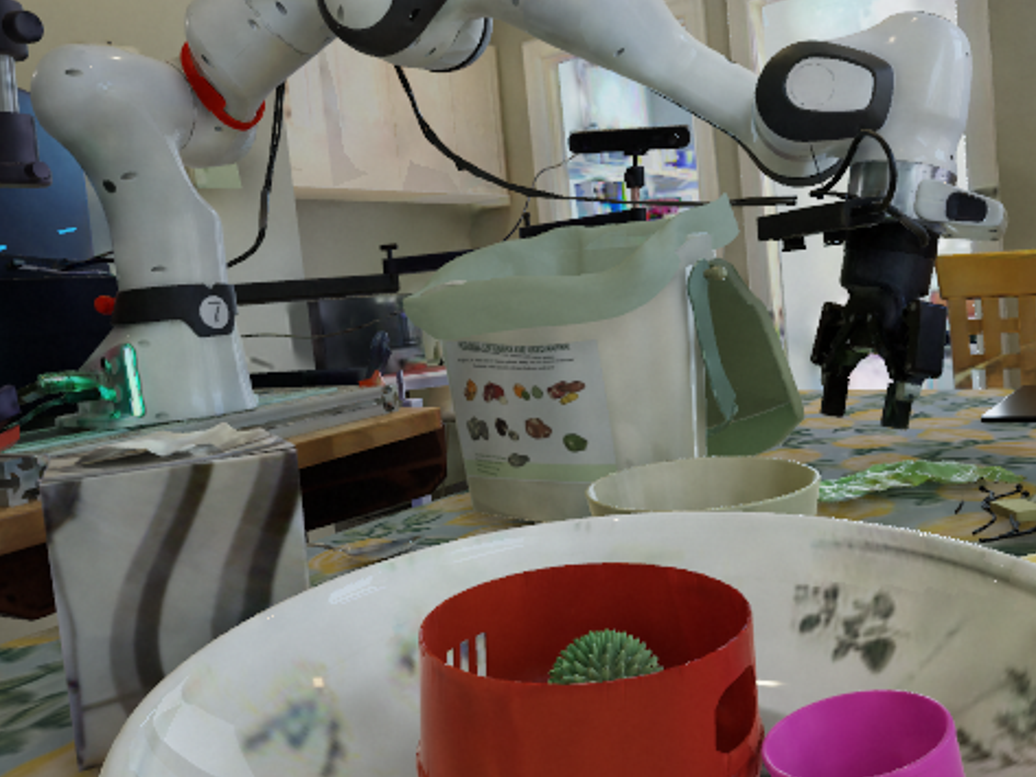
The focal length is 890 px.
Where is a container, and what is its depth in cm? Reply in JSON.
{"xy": [577, 257], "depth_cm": 86.3}
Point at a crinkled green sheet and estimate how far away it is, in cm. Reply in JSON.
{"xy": [910, 473], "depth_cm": 75.0}
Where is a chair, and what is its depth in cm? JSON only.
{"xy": [1026, 270], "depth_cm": 159.5}
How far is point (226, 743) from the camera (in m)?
0.305
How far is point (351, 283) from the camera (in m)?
1.399
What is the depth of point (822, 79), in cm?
72.3
